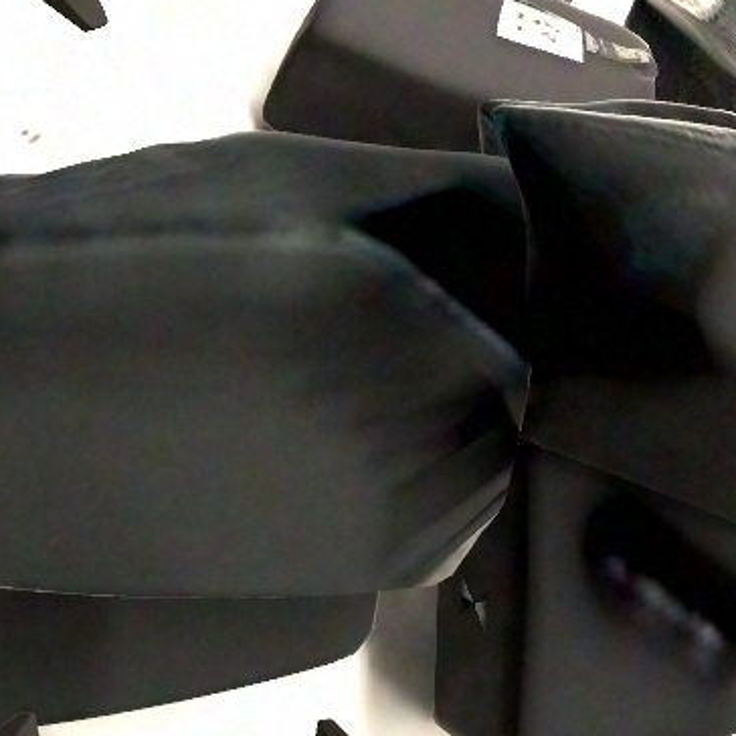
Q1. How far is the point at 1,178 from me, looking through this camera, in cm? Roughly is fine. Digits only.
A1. 15

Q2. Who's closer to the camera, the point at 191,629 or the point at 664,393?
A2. point at 664,393

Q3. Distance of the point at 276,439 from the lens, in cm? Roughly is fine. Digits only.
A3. 18

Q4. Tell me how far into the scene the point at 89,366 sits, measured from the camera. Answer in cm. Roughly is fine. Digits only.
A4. 16

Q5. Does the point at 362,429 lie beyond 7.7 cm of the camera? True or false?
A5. true

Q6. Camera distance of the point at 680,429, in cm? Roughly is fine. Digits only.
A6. 18

